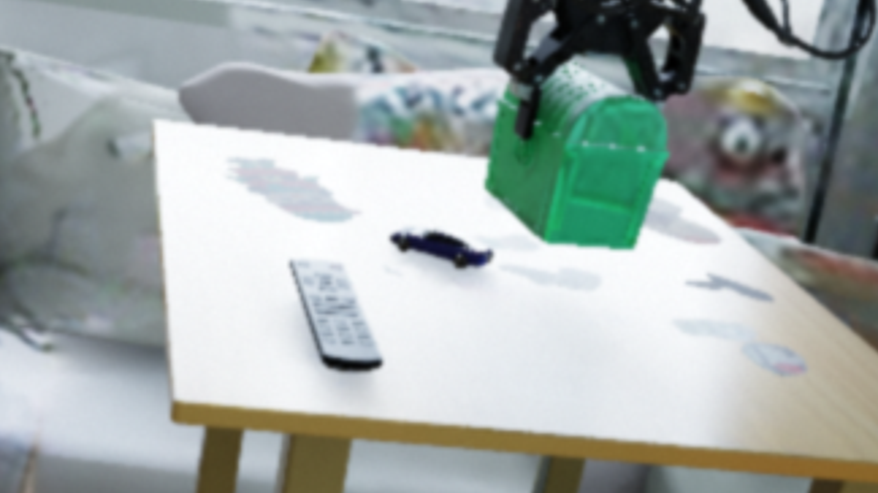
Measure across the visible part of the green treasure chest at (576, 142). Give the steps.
Real span ≈ 12.3 cm
Edge pixels: (541, 240), (600, 78)
Span in the image = √((600 − 541)² + (240 − 78)²) = 172 px
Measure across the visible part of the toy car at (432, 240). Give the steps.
Real span ≈ 7.6 cm
Edge pixels: (396, 230), (493, 258)
Span in the image = √((493 − 396)² + (258 − 230)²) = 101 px
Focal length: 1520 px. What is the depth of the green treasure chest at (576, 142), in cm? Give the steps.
Depth = focal length × real span ÷ span in the image = 1520 × 12.3 ÷ 172 = 108.7 cm
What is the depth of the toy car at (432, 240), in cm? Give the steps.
Depth = focal length × real span ÷ span in the image = 1520 × 7.6 ÷ 101 = 114.4 cm
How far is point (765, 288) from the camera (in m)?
1.17
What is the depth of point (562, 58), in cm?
104.5
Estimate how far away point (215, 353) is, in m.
0.89
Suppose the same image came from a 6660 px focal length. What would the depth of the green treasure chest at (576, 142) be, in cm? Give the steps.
Depth = focal length × real span ÷ span in the image = 6660 × 12.3 ÷ 172 = 476.3 cm
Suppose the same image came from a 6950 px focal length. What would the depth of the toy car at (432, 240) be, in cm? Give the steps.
Depth = focal length × real span ÷ span in the image = 6950 × 7.6 ÷ 101 = 523.0 cm
